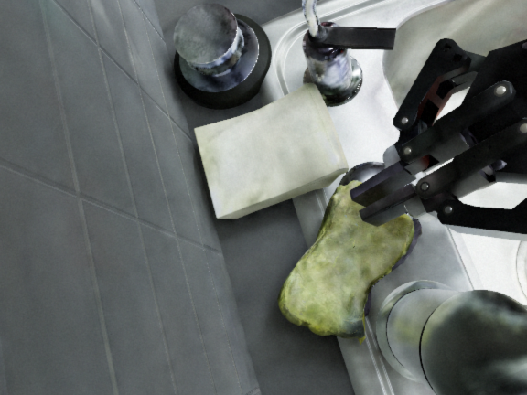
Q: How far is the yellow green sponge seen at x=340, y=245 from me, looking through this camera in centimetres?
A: 32.3 centimeters or so.
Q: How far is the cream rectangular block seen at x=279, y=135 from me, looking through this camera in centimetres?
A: 34.1 centimeters or so.
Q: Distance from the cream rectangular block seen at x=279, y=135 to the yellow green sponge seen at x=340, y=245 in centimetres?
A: Looks like 8.9 centimeters.
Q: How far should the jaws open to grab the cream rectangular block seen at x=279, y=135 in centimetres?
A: Around 10.0 centimeters across.
